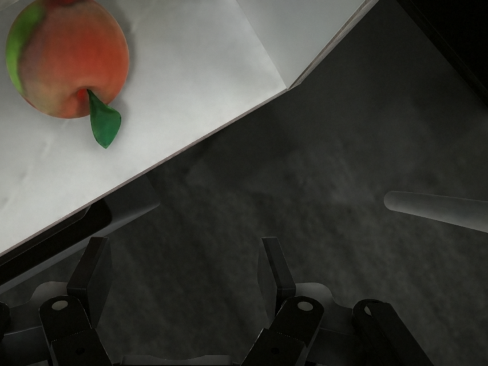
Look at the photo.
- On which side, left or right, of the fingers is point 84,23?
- left
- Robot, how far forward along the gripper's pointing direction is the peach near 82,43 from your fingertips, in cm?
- 11.1 centimetres
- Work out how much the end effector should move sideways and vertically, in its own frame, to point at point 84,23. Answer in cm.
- 6.1 centimetres left, 7.9 centimetres up
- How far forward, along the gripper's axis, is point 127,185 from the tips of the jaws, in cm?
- 35.0 centimetres
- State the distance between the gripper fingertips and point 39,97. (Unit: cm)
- 14.8 centimetres
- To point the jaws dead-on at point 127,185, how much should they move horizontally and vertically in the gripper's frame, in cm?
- 8.1 centimetres left, 12.6 centimetres down
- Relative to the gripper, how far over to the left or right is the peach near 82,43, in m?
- 0.061 metres left
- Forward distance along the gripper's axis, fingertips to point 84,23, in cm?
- 11.7 centimetres
